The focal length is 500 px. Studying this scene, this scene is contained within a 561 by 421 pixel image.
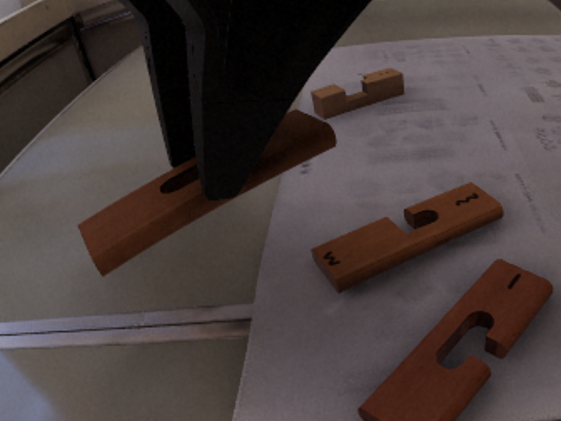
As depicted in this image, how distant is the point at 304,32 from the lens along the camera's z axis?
13.1 cm

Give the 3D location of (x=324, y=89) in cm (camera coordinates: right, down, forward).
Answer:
(2.9, -8.8, 36.0)

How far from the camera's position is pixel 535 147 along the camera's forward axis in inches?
10.82

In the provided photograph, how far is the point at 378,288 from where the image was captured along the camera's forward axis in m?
0.209

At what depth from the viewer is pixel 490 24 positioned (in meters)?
0.508

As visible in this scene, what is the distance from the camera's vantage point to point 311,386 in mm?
176

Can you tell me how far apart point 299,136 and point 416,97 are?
0.219m

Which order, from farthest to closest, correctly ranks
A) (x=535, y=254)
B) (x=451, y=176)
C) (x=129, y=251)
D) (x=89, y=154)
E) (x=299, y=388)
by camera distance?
(x=89, y=154) > (x=451, y=176) > (x=535, y=254) > (x=299, y=388) > (x=129, y=251)

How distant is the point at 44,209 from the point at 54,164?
86 millimetres

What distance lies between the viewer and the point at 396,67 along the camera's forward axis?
0.420 meters

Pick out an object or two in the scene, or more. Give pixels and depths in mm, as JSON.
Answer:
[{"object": "brown slotted wooden stick", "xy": [117, 229], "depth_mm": 153}]

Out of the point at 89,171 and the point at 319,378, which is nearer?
the point at 319,378

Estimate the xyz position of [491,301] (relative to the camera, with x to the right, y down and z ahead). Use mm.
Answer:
(80, 33, 176)

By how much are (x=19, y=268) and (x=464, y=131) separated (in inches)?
11.99

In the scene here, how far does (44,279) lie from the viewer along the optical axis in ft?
0.951

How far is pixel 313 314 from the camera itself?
0.675 feet

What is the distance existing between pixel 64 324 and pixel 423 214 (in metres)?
0.193
